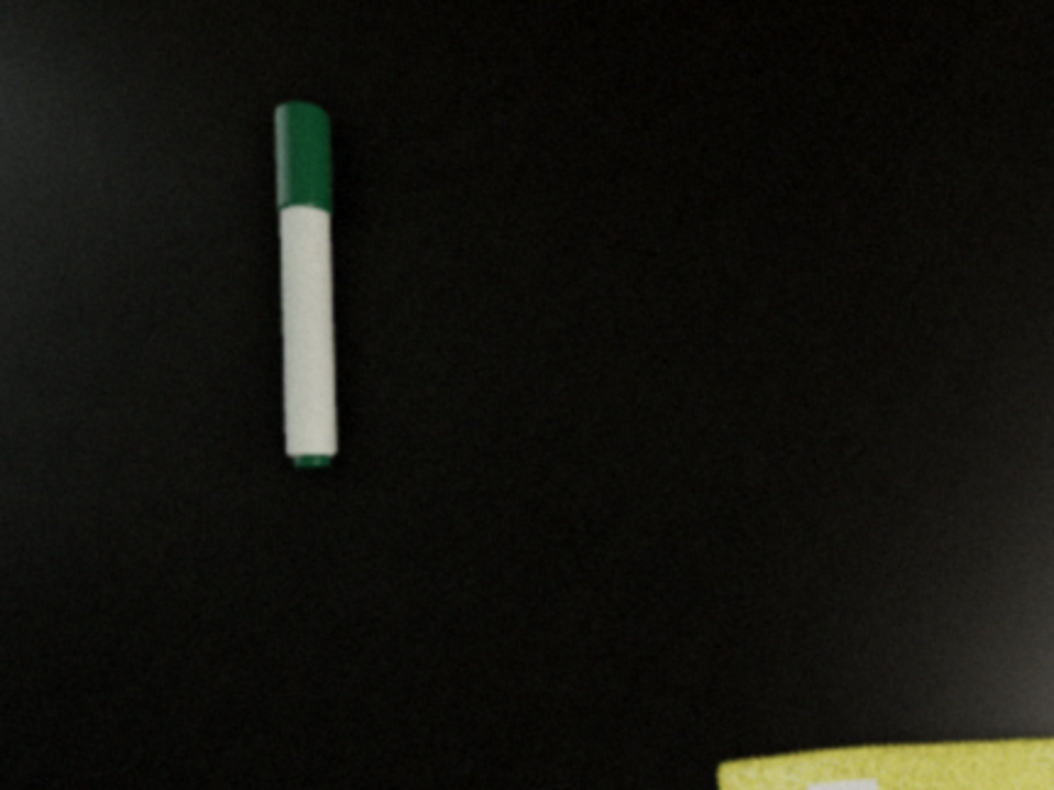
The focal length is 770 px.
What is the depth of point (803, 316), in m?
0.289
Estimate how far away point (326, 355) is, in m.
0.277
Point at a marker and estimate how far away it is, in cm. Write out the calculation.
Pixel: (309, 419)
Edges: (304, 205), (312, 466)
Apparent span = sqrt((312 - 304)**2 + (466 - 205)**2) = 261 px
Real span ~ 9.4 cm
Depth = focal length * real span / apparent span = 770 * 9.4 / 261 = 27.7 cm
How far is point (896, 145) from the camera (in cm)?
29.5
